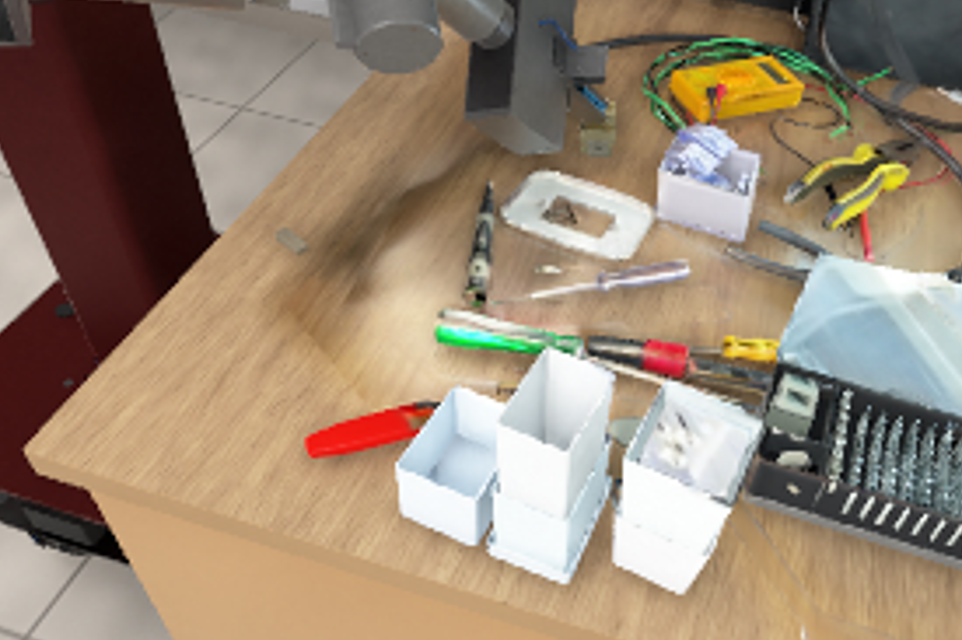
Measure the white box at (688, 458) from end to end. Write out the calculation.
True size ≈ 9.1 cm
Edges: (658, 535), (713, 397)
Size in the image = sqrt((713 - 658)^2 + (535 - 397)^2) = 149 px
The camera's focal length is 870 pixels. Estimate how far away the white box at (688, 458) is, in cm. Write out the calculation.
Depth = focal length * true size / size in the image = 870 * 9.1 / 149 = 53.1 cm
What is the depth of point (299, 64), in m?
2.38
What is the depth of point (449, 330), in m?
0.66
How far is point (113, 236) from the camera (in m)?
0.95
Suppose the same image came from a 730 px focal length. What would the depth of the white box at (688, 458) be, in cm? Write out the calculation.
Depth = focal length * true size / size in the image = 730 * 9.1 / 149 = 44.6 cm
